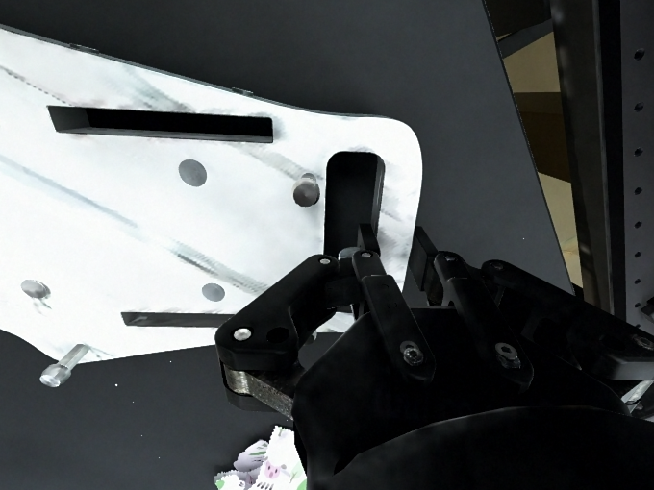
<question>I need to know which of the spot at (238, 289) and the spot at (59, 398) is farther from the camera.</question>
<answer>the spot at (59, 398)</answer>
<question>How much is the distance from the spot at (520, 9) to the spot at (59, 398)?</question>
<answer>806 mm</answer>
<question>What's the z-distance of the spot at (213, 269) from the camera?</question>
<answer>164 mm</answer>
<question>As seen in the photo, which lies farther from the camera: the spot at (201, 472) or the spot at (520, 9)?</question>
<answer>the spot at (520, 9)</answer>
